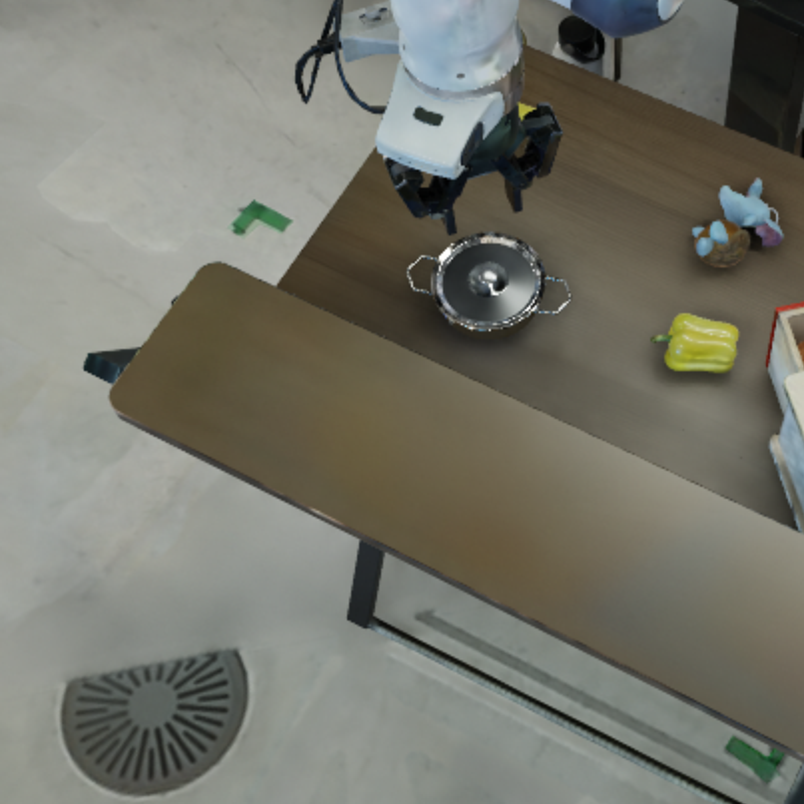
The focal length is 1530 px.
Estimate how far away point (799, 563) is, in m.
1.104
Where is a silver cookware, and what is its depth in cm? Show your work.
Pixel: (473, 288)
Opposite edges: (436, 281), (540, 281)
Span in pixels = 540 − 436 = 104 px
True span ≈ 9.0 cm
Depth = focal length × true span / span in pixels = 1530 × 9.0 / 104 = 132.4 cm
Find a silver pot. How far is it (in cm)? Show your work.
Pixel: (481, 334)
Opposite edges: (466, 236), (511, 334)
Span in pixels = √((511 − 466)² + (334 − 236)²) = 108 px
True span ≈ 9.8 cm
Depth = focal length × true span / span in pixels = 1530 × 9.8 / 108 = 138.8 cm
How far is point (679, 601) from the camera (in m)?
1.092
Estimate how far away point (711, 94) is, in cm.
233.5
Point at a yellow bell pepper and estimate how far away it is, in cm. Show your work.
Pixel: (683, 338)
Opposite edges: (650, 340), (735, 344)
Span in pixels = √((735 − 650)² + (344 − 340)²) = 85 px
True span ≈ 7.3 cm
Depth = focal length × true span / span in pixels = 1530 × 7.3 / 85 = 131.4 cm
